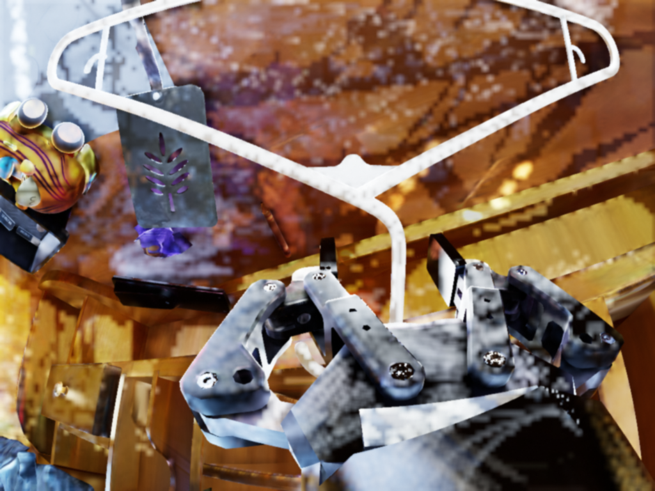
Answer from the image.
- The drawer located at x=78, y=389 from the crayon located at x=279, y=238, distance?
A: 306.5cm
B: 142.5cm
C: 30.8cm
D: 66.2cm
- C: 30.8cm
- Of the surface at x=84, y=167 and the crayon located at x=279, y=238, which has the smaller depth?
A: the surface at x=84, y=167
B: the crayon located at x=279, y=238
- A: the surface at x=84, y=167
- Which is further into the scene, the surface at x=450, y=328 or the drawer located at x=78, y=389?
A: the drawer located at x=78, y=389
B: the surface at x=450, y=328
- A: the drawer located at x=78, y=389
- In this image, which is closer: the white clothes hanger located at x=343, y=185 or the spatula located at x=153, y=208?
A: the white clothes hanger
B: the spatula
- A: the white clothes hanger
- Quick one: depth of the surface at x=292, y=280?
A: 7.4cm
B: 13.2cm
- B: 13.2cm
